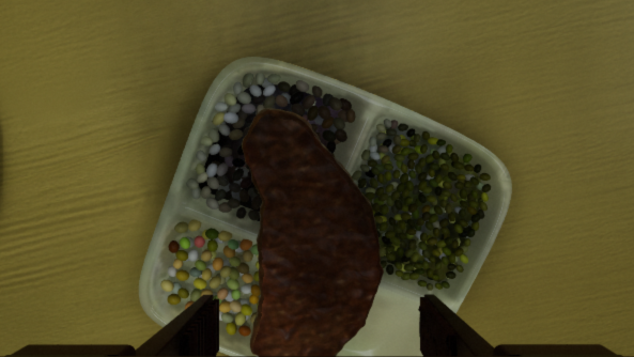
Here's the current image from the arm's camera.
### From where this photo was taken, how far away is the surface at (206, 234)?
9.7 in.

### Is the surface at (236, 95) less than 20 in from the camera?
Yes.

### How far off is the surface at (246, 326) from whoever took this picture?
10.4 in.

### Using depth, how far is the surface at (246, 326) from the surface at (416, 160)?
5.2 in.

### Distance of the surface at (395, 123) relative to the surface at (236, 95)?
3.2 in.

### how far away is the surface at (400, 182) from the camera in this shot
9.4 in.

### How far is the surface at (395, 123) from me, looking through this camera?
9.0 in.

